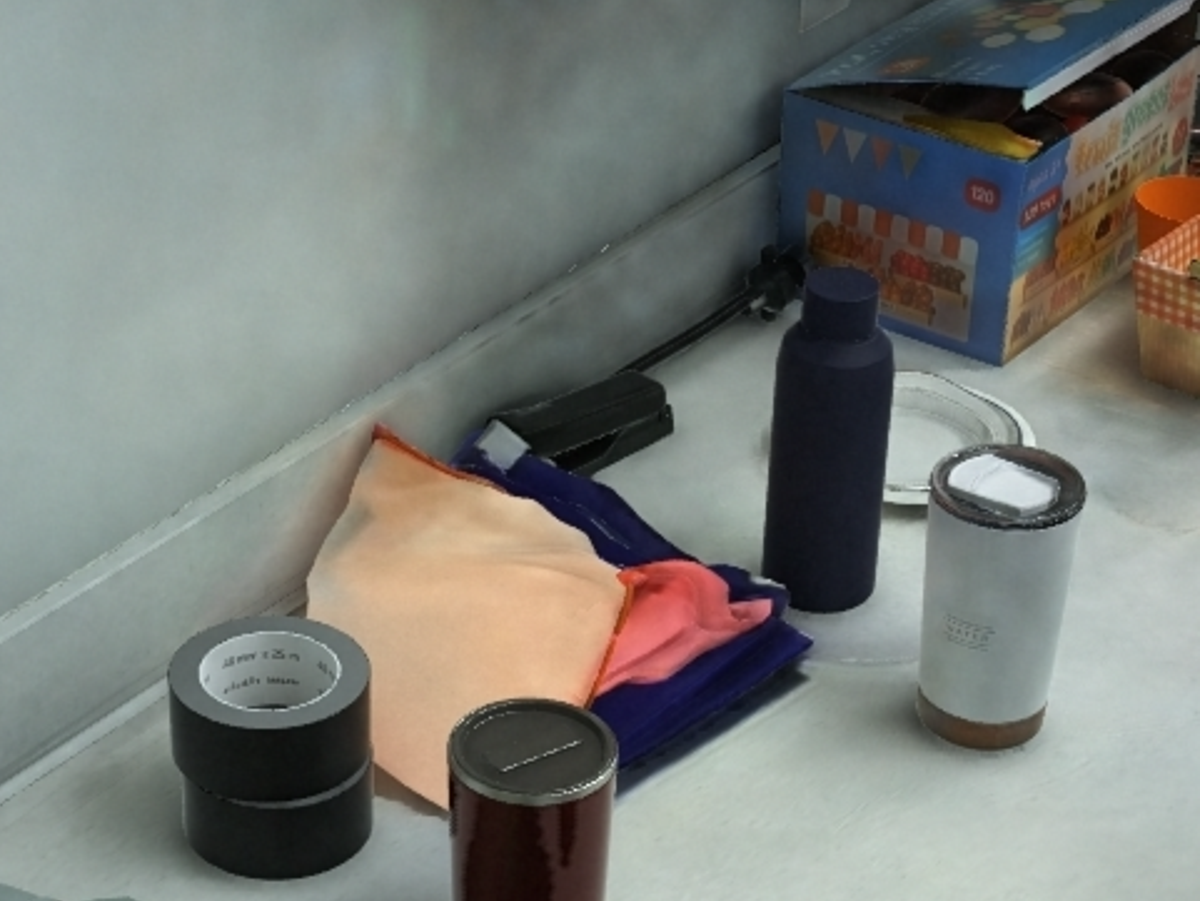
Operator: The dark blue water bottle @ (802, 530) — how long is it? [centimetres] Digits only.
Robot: 22
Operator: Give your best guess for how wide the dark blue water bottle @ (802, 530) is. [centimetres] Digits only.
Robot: 7
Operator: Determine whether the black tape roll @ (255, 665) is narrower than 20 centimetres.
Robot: Yes
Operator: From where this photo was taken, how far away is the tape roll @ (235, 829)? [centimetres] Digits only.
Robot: 172
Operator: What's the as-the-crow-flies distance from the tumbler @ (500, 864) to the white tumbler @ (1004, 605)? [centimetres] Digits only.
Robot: 37
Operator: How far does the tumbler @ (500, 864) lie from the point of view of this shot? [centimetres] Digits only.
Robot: 160
